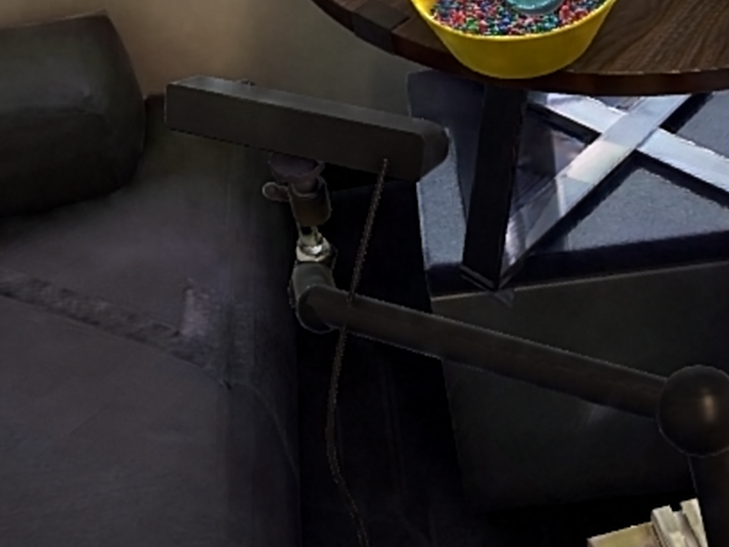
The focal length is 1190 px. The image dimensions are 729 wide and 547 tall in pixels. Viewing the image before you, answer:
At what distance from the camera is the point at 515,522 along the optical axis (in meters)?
1.85

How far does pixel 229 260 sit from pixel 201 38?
1.557 ft

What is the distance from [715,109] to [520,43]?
700 millimetres

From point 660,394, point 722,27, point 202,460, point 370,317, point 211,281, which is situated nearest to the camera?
point 660,394

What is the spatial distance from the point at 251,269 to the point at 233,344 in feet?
0.51

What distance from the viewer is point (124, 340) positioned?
1.72 m

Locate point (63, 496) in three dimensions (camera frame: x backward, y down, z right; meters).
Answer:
(-1.567, 0.289, -0.393)

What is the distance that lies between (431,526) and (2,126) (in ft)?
2.98

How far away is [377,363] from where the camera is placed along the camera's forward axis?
6.852 feet

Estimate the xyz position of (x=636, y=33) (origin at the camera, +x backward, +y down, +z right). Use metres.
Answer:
(-0.983, -0.201, 0.228)

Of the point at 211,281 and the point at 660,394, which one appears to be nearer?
the point at 660,394

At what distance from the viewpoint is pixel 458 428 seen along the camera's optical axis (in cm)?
164.9

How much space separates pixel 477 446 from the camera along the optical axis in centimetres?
168.3

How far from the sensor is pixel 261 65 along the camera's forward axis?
214.4 centimetres

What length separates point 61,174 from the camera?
187.7 cm

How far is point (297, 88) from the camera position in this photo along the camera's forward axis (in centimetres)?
219.1

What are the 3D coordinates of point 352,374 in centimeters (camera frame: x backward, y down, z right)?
(-208.2, 17.5, -2.0)

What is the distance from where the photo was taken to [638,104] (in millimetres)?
1530

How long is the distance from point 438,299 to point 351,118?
0.80 meters

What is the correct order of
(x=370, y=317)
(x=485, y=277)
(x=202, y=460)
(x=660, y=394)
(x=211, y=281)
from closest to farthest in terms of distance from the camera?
(x=660, y=394)
(x=370, y=317)
(x=485, y=277)
(x=202, y=460)
(x=211, y=281)

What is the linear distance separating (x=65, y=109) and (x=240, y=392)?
0.53m

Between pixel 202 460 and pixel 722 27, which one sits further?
pixel 202 460
